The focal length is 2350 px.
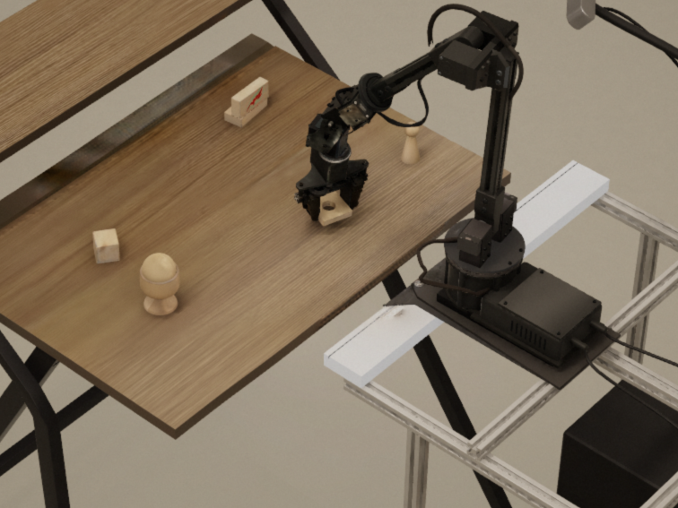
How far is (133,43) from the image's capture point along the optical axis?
306.6cm

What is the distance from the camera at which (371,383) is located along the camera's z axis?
2.837m

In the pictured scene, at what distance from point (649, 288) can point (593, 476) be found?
0.290m

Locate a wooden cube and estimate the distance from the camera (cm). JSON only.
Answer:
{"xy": [102, 248], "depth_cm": 292.7}

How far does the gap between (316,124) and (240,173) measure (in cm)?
21.7

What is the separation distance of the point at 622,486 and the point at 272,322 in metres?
0.532

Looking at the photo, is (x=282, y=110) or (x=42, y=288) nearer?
(x=42, y=288)

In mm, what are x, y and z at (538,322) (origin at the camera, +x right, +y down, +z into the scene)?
(239, 83, 2811)

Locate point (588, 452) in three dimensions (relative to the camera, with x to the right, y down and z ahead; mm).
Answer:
(325, 258, 3062)

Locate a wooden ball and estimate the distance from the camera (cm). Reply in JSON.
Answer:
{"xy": [157, 265], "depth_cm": 283.0}

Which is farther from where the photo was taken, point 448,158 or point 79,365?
point 448,158

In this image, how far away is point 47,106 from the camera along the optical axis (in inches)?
116.70

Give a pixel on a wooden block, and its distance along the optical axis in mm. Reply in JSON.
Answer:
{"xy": [244, 106], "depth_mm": 3136}

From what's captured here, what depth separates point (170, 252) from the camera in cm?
296.1

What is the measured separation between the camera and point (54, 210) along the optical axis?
118.82 inches

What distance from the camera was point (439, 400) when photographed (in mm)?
3456

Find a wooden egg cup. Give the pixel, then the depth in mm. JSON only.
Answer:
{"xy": [157, 302], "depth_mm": 2872}

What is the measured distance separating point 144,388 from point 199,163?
422 millimetres

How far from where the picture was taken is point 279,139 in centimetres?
313.3

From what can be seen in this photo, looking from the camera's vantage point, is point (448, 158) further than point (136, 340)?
Yes

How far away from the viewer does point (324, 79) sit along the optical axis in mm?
3233
